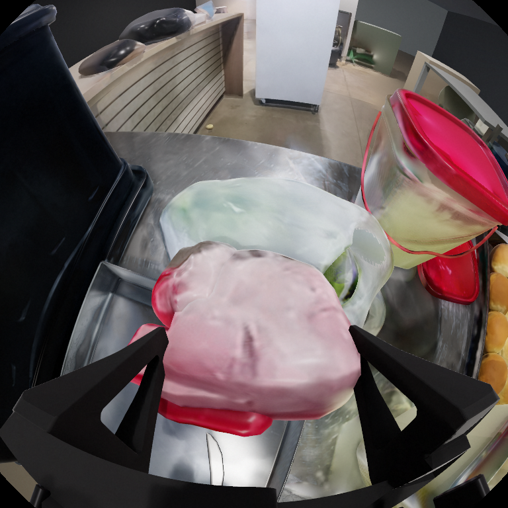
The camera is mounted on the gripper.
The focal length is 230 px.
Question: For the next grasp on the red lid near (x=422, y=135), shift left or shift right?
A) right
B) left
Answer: A) right

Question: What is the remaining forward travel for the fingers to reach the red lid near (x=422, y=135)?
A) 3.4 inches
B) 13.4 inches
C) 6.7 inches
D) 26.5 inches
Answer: A) 3.4 inches

